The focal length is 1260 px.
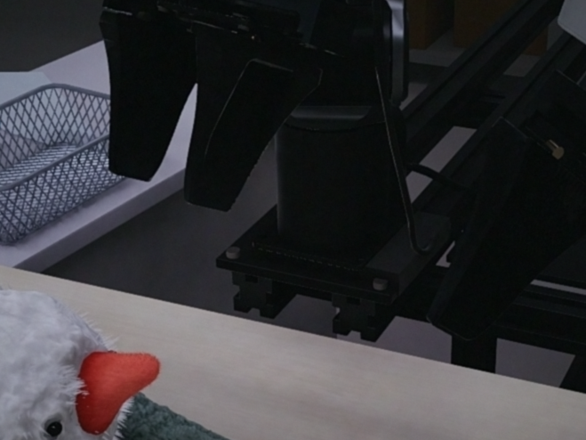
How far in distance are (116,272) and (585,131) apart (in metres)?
0.734

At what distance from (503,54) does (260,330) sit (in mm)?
512

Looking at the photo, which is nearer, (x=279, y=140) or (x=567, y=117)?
(x=567, y=117)

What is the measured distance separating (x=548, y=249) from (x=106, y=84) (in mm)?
955

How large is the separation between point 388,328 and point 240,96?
1.704m

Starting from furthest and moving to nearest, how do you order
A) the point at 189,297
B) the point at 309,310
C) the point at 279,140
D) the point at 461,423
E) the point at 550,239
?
the point at 309,310
the point at 189,297
the point at 279,140
the point at 461,423
the point at 550,239

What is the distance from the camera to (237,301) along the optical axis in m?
0.833

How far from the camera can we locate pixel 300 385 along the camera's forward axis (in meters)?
0.753

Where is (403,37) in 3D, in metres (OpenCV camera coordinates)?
(0.065, -0.108, 0.745)

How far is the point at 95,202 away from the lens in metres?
1.077

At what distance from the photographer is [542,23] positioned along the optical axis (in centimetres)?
132.3

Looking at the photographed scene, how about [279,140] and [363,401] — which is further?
[279,140]

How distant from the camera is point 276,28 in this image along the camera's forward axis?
513 millimetres

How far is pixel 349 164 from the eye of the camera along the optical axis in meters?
0.772

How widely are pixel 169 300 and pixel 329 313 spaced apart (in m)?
0.315

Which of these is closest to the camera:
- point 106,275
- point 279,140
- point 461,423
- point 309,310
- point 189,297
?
point 461,423

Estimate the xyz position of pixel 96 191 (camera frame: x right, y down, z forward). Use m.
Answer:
(-0.171, -0.025, 1.098)

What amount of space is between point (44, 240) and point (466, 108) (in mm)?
392

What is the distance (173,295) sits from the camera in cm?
118.9

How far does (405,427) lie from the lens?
0.713 metres

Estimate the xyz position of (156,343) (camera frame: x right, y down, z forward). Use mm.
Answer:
(-86, 78, 800)

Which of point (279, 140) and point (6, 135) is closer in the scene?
point (279, 140)

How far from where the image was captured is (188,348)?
2.601 feet
